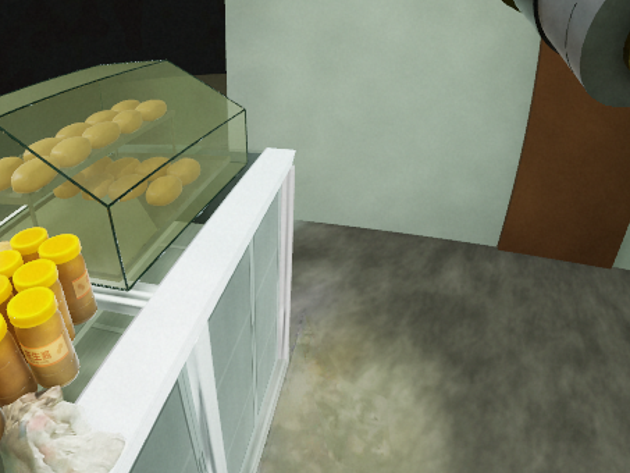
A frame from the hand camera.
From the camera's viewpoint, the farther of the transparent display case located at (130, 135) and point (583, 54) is the transparent display case located at (130, 135).
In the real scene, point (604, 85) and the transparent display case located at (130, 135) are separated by 69 centimetres, point to point.
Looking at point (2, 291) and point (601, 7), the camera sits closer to point (601, 7).
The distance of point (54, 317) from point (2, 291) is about 8 centimetres.
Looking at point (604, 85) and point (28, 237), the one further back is point (28, 237).
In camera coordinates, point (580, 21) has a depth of 11 centimetres.
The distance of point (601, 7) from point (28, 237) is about 64 centimetres.
